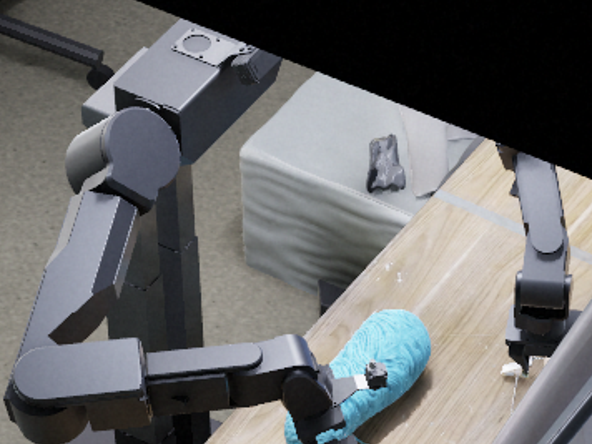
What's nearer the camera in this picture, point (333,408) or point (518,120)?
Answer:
point (518,120)
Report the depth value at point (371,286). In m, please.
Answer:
4.68
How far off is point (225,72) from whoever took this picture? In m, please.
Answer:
4.27
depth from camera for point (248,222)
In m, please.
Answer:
5.91
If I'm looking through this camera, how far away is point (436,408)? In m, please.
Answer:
4.49
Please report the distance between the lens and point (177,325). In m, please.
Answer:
4.75
